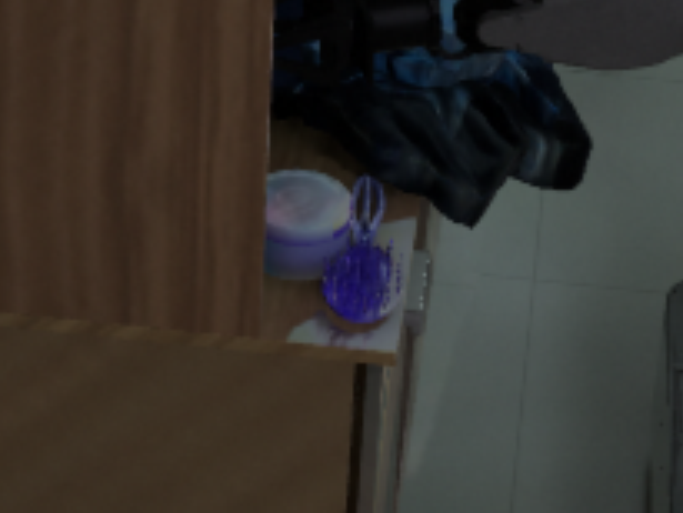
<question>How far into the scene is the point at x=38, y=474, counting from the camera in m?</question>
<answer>Roughly 2.90 meters</answer>
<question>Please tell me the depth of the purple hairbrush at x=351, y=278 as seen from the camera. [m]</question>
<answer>Roughly 2.83 meters</answer>
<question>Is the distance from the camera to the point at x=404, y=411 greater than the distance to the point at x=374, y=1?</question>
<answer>Yes</answer>
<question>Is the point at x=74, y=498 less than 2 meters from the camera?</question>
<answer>No</answer>
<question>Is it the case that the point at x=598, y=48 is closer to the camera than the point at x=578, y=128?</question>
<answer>Yes</answer>
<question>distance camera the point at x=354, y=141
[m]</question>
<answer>Roughly 2.95 meters</answer>
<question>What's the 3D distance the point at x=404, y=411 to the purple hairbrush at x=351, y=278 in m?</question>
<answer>Roughly 0.53 meters</answer>
